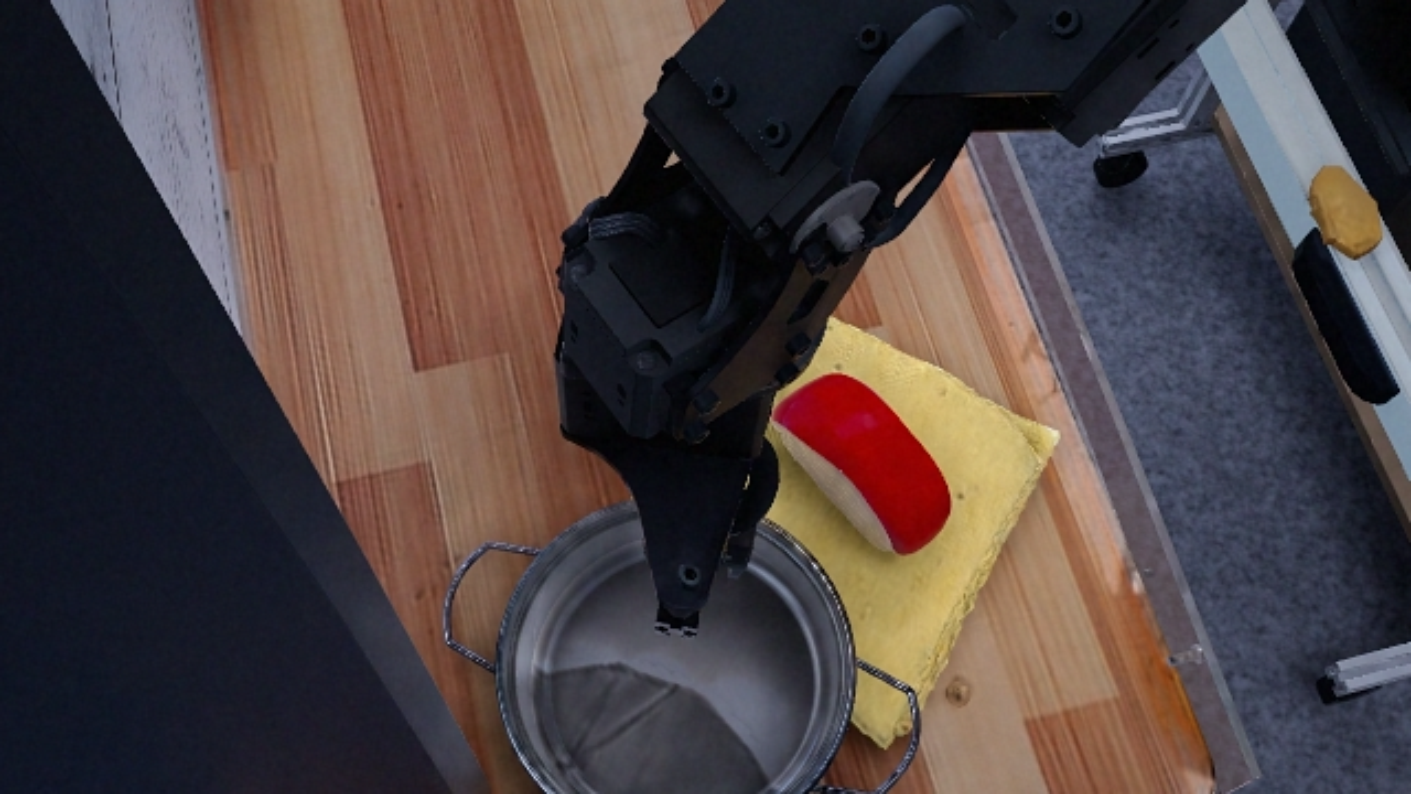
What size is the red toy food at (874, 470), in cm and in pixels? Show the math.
True size: about 5.9 cm
Endpoints: (803, 386), (932, 539)
Size in the image = sqrt((932 - 803)^2 + (539 - 386)^2) = 200 px
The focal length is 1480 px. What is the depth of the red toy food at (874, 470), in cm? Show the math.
Depth = focal length * true size / size in the image = 1480 * 5.9 / 200 = 43.7 cm
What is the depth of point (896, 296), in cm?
48.9
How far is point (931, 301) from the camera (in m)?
0.49
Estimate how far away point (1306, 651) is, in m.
1.06
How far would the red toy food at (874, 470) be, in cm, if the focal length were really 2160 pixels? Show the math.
Depth = focal length * true size / size in the image = 2160 * 5.9 / 200 = 63.7 cm
